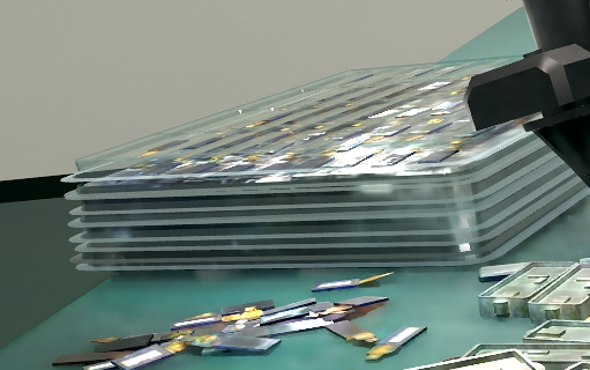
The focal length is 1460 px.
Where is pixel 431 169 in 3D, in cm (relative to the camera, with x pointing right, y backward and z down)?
(7.1, -76.0, -0.8)

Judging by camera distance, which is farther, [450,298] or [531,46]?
[531,46]

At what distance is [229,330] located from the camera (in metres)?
0.700

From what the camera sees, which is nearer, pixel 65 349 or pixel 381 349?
pixel 381 349

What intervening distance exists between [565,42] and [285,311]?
0.696 ft

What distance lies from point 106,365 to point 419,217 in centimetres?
19.1

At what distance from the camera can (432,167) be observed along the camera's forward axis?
30.17 inches

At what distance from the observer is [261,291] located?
2.543 ft

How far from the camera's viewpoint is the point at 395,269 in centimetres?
77.9

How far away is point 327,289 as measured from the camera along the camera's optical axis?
2.472ft

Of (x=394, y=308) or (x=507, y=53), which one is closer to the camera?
(x=394, y=308)

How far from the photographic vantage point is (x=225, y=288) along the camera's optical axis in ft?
2.608

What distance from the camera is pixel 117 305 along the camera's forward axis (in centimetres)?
79.3

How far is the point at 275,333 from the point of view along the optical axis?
68.4 cm

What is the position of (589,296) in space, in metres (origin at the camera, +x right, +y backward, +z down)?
(0.129, -0.637, 0.049)

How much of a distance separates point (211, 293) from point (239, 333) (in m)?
0.099

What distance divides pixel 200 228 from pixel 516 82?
0.215m

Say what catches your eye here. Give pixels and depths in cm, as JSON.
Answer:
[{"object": "small display", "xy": [158, 354], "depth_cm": 67.6}]
